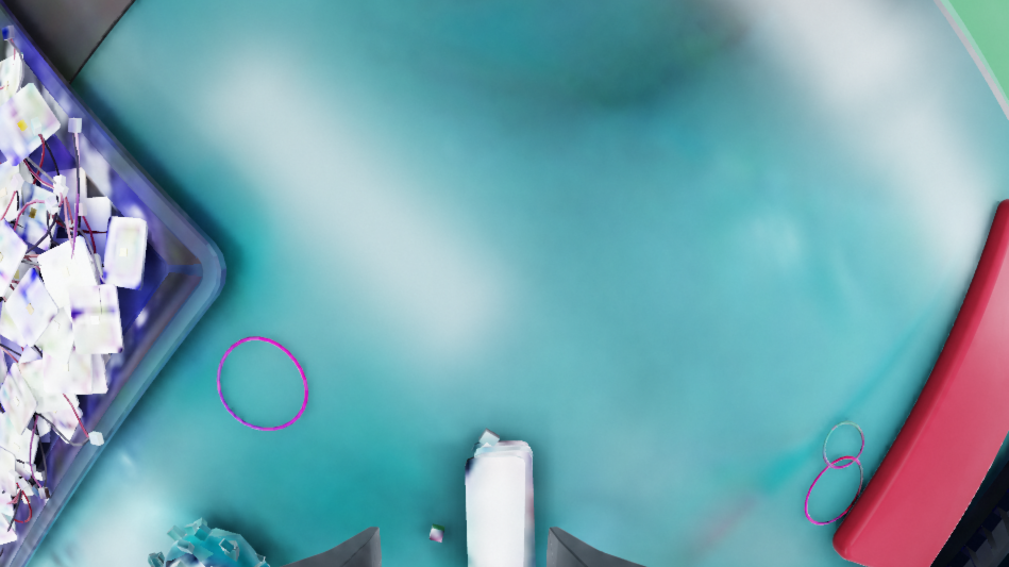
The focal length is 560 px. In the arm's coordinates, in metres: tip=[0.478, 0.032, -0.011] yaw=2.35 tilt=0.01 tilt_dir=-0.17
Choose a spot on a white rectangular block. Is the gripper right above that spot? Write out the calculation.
White rectangular block: pixel (502, 533)
Going straight down, the gripper lands at: (465, 498)
Offset right in the picture ~ 0.013 m
Offset up in the picture ~ -0.007 m
Picture right, in the arm's axes = (cos(yaw), sin(yaw)) = (cos(2.35), sin(2.35)) = (-0.703, 0.711)
Picture up, in the arm's axes = (-sin(yaw), cos(yaw)) = (-0.711, -0.703)
Move = offset right * picture right + offset up * picture up = 0.013 * (-0.703, 0.711) + (-0.007) * (-0.711, -0.703) = (-0.004, 0.014) m
New position = tip + move = (0.478, 0.032) + (-0.004, 0.014) = (0.474, 0.046) m
Distance to move = sqrt((-0.004)**2 + 0.014**2) = 0.015 m
Lined up (within 0.02 m)? 0.015 < 0.02, so yes
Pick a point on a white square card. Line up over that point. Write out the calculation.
White square card: pixel (32, 321)
Going straight down, the gripper lands at: (465, 498)
Offset right in the picture ~ -0.157 m
Offset up in the picture ~ 0.061 m
Picture right, in the arm's axes = (cos(yaw), sin(yaw)) = (cos(2.35), sin(2.35)) = (-0.703, 0.711)
Picture up, in the arm's axes = (-sin(yaw), cos(yaw)) = (-0.711, -0.703)
Move = offset right * picture right + offset up * picture up = -0.157 * (-0.703, 0.711) + 0.061 * (-0.711, -0.703) = (0.067, -0.155) m
New position = tip + move = (0.478, 0.032) + (0.067, -0.155) = (0.545, -0.123) m
Distance to move = sqrt(0.067**2 + (-0.155)**2) = 0.169 m
Lined up before the move (within 0.02 m)? 0.169 >= 0.02, so no
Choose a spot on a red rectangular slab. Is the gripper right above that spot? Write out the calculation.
Red rectangular slab: pixel (960, 414)
Going straight down, the gripper lands at: (465, 498)
Offset right in the picture ~ 0.208 m
Offset up in the picture ~ 0.017 m
Picture right, in the arm's axes = (cos(yaw), sin(yaw)) = (cos(2.35), sin(2.35)) = (-0.703, 0.711)
Picture up, in the arm's axes = (-sin(yaw), cos(yaw)) = (-0.711, -0.703)
Move = offset right * picture right + offset up * picture up = 0.208 * (-0.703, 0.711) + 0.017 * (-0.711, -0.703) = (-0.158, 0.136) m
New position = tip + move = (0.478, 0.032) + (-0.158, 0.136) = (0.320, 0.168) m
Distance to move = sqrt((-0.158)**2 + 0.136**2) = 0.208 m
Lined up (within 0.02 m)? 0.208 >= 0.02, so no
